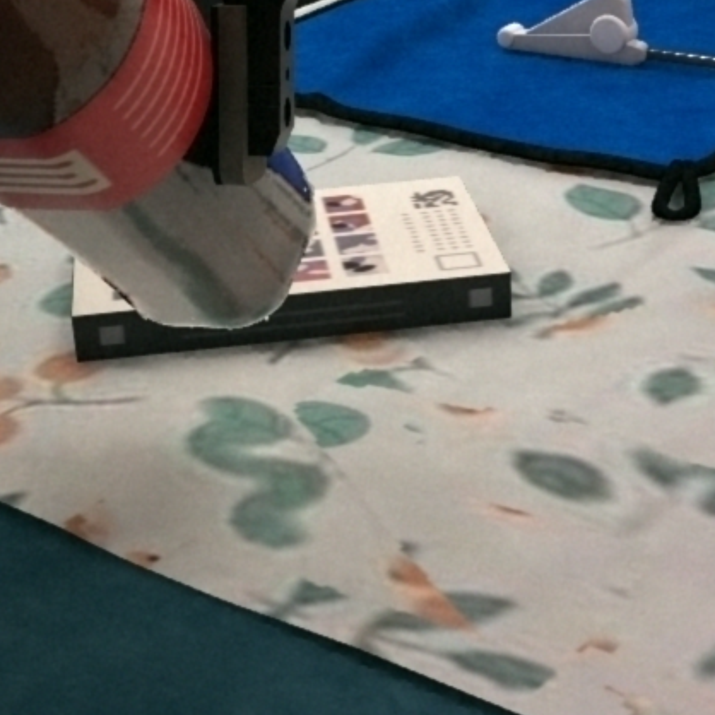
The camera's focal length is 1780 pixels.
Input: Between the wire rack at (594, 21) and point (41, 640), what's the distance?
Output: 46.9 centimeters
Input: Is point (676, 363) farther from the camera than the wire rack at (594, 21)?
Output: no
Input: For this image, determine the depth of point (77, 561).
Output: 47.2 centimeters
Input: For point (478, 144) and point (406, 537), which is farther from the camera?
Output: point (478, 144)
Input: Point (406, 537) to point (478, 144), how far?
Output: 29.5 centimeters
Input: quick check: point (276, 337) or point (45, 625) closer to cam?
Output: point (45, 625)
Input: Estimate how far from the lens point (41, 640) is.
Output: 44.0 centimeters
